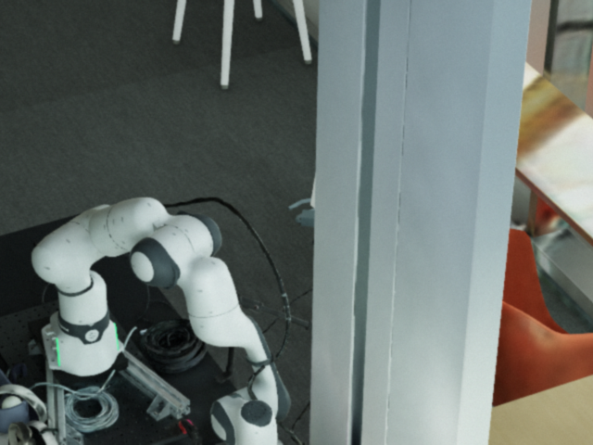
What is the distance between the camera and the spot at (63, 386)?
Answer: 4.24 m
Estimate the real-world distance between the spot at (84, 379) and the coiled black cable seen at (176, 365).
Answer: 0.23 m
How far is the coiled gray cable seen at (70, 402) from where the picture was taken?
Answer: 4.24 m
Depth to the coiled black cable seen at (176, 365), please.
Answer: 4.37 m
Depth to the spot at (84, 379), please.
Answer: 4.27 m
